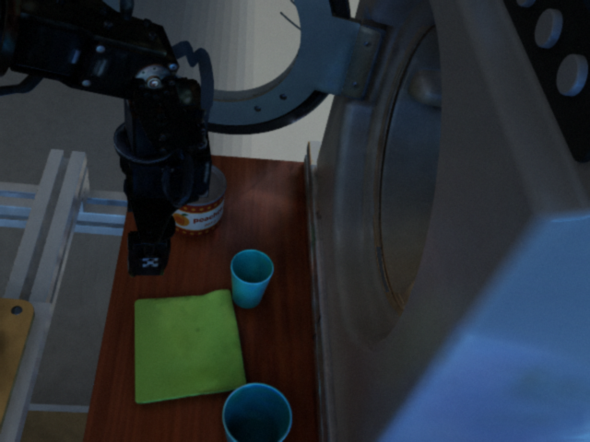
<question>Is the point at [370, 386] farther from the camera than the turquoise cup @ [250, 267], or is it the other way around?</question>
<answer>the turquoise cup @ [250, 267]</answer>
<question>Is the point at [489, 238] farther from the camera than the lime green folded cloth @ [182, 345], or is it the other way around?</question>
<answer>the lime green folded cloth @ [182, 345]</answer>
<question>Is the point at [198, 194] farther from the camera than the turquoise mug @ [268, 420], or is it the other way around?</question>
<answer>the turquoise mug @ [268, 420]</answer>
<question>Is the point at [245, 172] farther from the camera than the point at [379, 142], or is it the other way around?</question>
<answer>the point at [245, 172]</answer>
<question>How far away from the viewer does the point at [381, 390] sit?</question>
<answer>42.1cm</answer>
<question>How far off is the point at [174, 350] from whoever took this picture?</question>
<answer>59.5cm</answer>
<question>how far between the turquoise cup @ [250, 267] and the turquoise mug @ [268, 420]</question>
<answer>15.3cm</answer>
